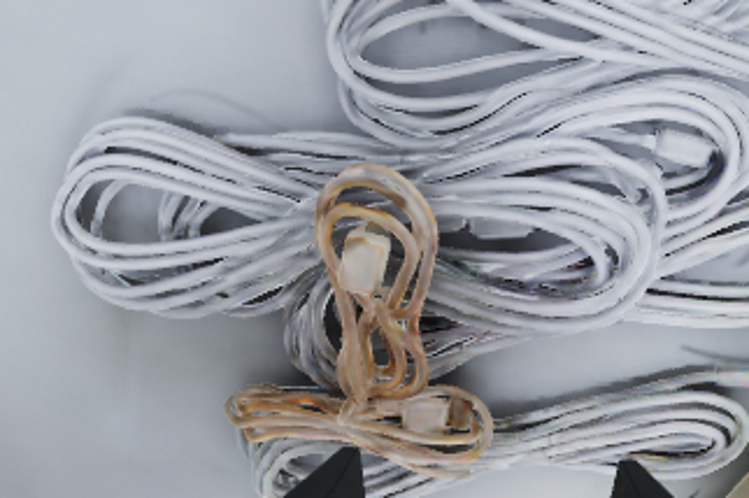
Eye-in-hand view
**Question:** If the jaws kept going straight ahead, would they pass within 1 inch of the orange-beige cable at (354, 368)?
**Answer:** no

**Question:** How far would my fingertips travel in a straight line to get to the point at (287, 238)? No need to be exact.
**Answer:** The point at (287, 238) is 4 inches away.

**Question:** Determine if the end effector, advanced 5.7 inches along its pointing direction, would still be short of the orange-beige cable at (354, 368).
**Answer:** no

